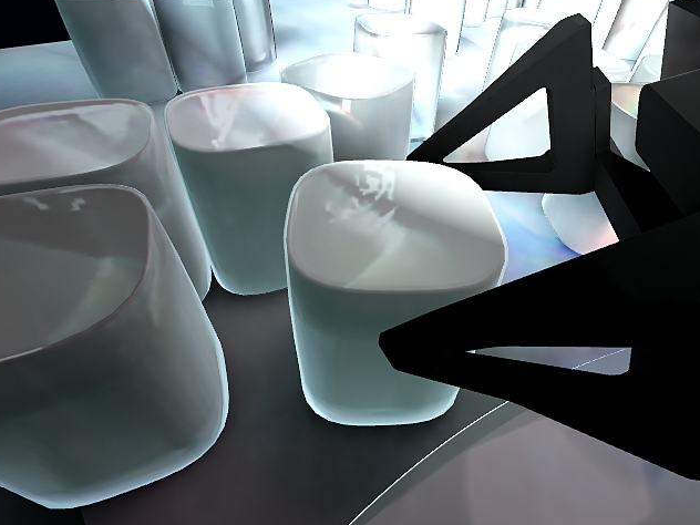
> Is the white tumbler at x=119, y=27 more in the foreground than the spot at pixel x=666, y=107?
No
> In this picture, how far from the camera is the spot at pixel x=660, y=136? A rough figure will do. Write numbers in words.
Three inches
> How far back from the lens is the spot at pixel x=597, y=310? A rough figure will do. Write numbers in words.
Two inches
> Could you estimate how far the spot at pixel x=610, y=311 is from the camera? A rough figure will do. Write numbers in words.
Two inches
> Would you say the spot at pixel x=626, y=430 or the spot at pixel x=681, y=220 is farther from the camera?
The spot at pixel x=626, y=430
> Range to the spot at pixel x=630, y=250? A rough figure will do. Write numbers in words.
Two inches
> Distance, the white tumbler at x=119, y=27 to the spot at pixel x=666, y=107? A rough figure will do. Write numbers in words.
Seventeen inches
